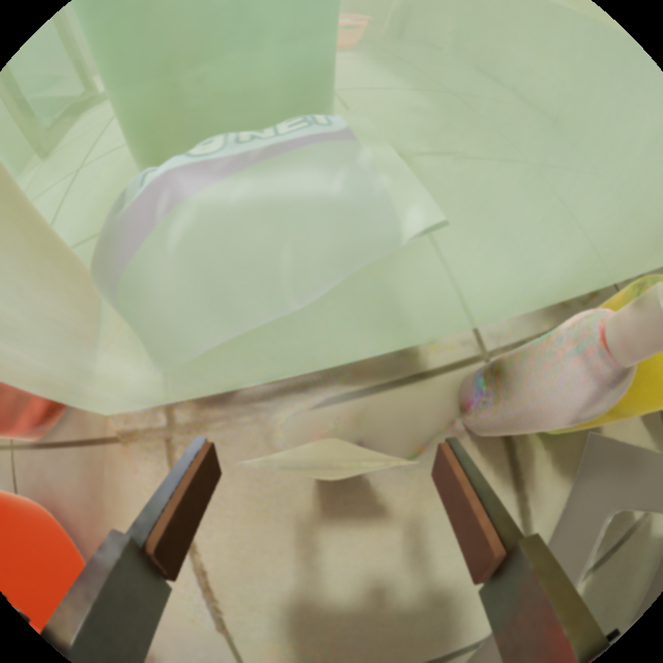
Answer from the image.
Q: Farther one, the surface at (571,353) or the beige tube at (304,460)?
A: The farther one is the surface at (571,353).
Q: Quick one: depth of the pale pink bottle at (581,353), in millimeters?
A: It's about 104 millimeters away.
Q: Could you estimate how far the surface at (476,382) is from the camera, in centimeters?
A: Estimated at 20.2 centimeters.
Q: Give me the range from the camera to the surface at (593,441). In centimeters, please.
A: Roughly 20.1 centimeters from the viewpoint.
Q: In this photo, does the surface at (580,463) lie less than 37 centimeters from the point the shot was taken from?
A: yep
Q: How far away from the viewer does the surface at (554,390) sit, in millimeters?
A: Somewhere near 121 millimeters.
